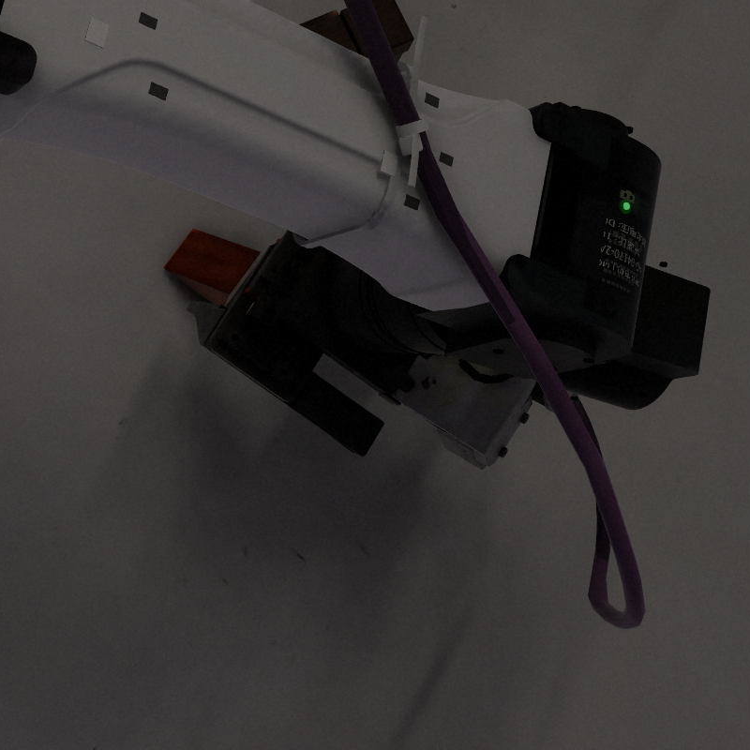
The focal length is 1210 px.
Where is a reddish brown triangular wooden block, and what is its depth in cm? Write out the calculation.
Position in the image: (222, 277)
Edges: (193, 289), (228, 240)
Size in pixels = sqrt((228 - 193)^2 + (289 - 240)^2) = 60 px
Physical size: about 3.5 cm
Distance = focal length * physical size / size in pixels = 1210 * 3.5 / 60 = 70.6 cm
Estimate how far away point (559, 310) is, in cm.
38.7
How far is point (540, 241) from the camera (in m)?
0.382
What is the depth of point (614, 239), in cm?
39.8
